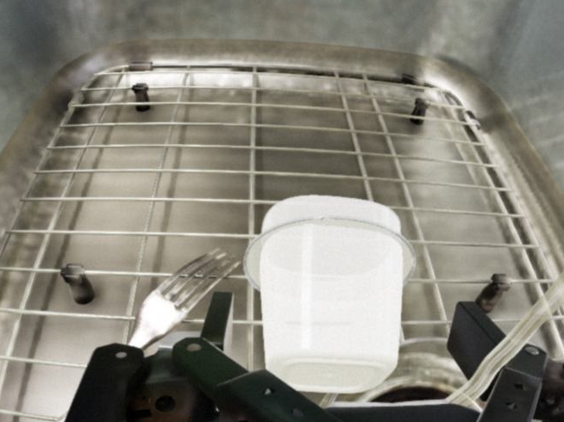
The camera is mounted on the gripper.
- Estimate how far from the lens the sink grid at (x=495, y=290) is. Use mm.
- 230 mm.
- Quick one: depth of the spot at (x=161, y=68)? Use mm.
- 386 mm.
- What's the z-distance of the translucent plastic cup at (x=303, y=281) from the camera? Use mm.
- 156 mm.
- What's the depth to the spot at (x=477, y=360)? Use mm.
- 135 mm.
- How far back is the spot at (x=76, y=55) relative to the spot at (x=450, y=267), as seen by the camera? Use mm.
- 78 mm.
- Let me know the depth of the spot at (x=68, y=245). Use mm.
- 250 mm.
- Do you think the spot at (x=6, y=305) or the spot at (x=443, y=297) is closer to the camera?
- The spot at (x=6, y=305).
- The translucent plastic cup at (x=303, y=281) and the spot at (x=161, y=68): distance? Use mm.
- 303 mm.
